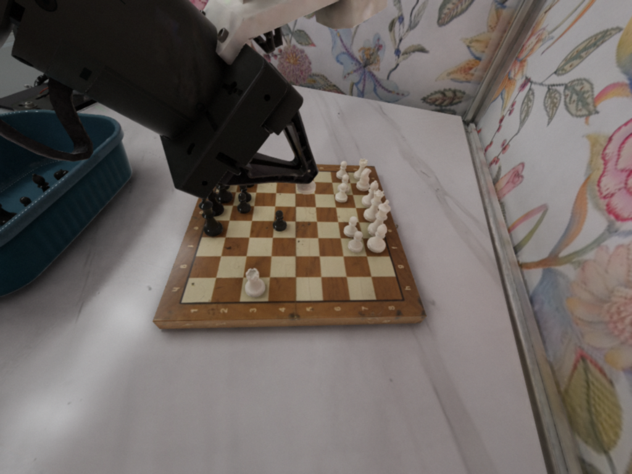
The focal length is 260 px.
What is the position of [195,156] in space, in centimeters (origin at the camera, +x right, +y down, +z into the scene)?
(-5.0, -3.4, 10.8)

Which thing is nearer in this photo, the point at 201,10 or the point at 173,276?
the point at 201,10

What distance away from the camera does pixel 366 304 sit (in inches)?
9.45

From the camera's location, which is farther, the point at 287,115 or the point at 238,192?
the point at 238,192

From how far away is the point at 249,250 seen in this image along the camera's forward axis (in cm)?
27.1

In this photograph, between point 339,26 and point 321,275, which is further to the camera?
point 321,275

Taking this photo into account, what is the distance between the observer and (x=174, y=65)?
99mm

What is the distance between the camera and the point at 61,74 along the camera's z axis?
0.09 meters

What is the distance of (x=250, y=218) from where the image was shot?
301mm

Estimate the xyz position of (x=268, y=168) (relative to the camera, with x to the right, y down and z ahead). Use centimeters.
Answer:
(-3.3, -4.7, 17.7)

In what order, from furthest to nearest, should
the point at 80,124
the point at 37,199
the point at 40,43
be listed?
the point at 37,199, the point at 80,124, the point at 40,43

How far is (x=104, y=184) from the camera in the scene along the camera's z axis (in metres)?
0.30

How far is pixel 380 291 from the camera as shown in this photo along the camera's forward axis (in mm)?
250

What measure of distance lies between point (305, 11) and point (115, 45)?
76 millimetres

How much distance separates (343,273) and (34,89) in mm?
697

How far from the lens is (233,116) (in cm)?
10.0

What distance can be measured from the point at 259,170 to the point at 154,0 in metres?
0.09

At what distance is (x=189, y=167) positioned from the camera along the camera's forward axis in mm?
109

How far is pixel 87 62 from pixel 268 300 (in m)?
0.19

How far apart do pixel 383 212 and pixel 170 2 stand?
225mm

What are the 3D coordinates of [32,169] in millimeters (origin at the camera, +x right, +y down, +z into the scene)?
(-381, -91, 349)

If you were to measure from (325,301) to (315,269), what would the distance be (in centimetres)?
3.6

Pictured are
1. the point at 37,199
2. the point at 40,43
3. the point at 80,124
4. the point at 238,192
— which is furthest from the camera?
the point at 238,192
